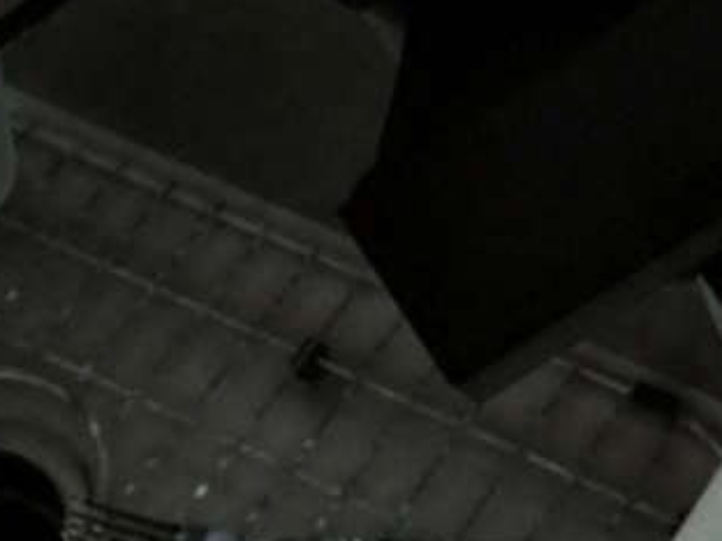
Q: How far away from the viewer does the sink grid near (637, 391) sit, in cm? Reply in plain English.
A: The camera is separated from the sink grid near (637, 391) by 123 centimeters.
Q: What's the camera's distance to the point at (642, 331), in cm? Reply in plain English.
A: In camera coordinates, the point at (642, 331) has a depth of 123 centimeters.
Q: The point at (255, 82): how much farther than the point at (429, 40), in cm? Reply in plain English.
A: The range offset of the point at (255, 82) beyond the point at (429, 40) is 77 centimeters.
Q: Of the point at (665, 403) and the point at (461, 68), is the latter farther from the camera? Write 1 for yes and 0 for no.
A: 0
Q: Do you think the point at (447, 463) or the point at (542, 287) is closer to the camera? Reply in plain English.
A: Checking the point at (447, 463) against the point at (542, 287), the one with less depth is the point at (542, 287).
